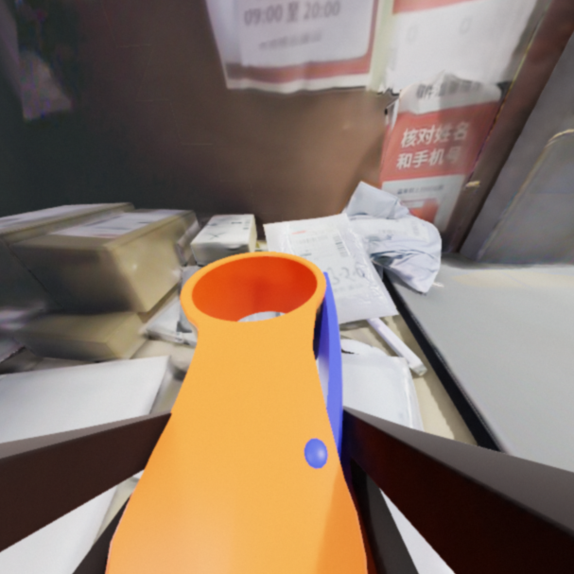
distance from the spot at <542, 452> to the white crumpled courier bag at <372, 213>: 12.9in.
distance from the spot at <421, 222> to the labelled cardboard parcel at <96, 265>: 17.1in.
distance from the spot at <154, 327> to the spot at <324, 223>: 10.7in.
